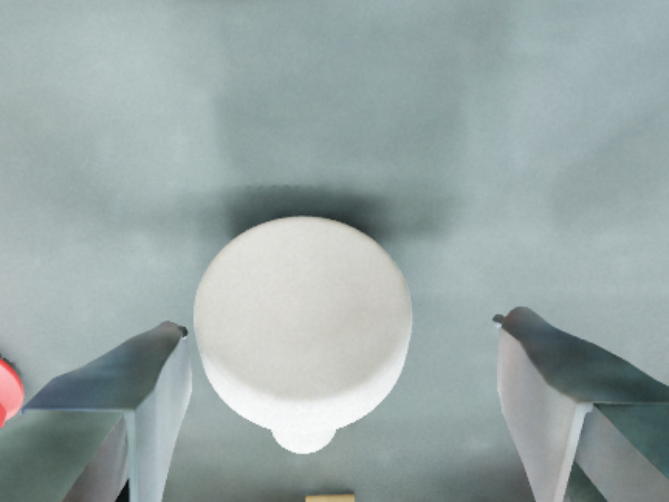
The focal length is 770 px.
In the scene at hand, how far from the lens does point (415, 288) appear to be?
14.5 cm

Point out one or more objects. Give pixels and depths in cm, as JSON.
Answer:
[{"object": "white bolt", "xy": [339, 321], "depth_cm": 11.6}]

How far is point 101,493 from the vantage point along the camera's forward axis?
0.082m

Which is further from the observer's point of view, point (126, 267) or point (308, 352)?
point (126, 267)

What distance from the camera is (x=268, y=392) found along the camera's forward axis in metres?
0.109

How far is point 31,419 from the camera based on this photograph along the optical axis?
86mm

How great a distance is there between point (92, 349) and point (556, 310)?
93 millimetres

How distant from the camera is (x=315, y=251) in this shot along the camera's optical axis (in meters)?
0.122

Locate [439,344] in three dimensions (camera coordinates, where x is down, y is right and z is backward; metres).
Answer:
(0.019, 0.021, -0.158)

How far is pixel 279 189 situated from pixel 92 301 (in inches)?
1.81

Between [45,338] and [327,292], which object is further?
[45,338]

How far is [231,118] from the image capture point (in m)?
0.114

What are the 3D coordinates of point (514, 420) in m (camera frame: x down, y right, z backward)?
(0.024, 0.026, -0.112)

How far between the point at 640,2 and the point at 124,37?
2.71 inches

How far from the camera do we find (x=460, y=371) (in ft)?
0.543

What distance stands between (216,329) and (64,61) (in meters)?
0.044

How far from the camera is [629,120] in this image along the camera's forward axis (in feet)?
0.386

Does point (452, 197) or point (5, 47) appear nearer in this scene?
point (5, 47)
